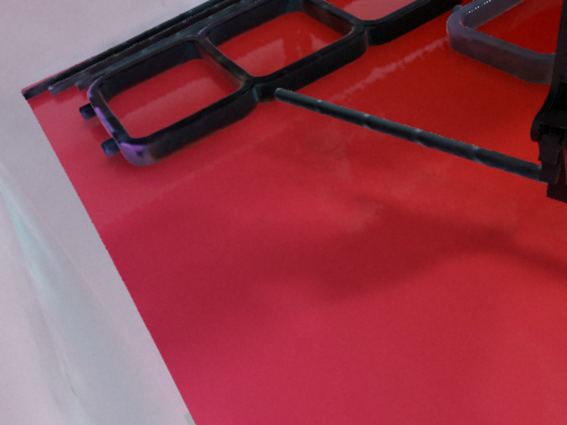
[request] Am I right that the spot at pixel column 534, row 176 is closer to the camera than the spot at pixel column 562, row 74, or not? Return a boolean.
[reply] False
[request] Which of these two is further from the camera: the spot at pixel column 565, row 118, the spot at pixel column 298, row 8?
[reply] The spot at pixel column 298, row 8
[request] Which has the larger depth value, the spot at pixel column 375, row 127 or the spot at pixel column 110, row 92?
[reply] The spot at pixel column 110, row 92
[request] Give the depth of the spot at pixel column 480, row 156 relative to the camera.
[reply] 43.9 cm
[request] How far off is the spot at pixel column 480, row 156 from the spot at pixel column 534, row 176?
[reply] 4.1 cm
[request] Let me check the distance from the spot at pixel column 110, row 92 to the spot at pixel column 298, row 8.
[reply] 25.1 cm
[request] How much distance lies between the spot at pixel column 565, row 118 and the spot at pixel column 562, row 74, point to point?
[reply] 2.6 cm
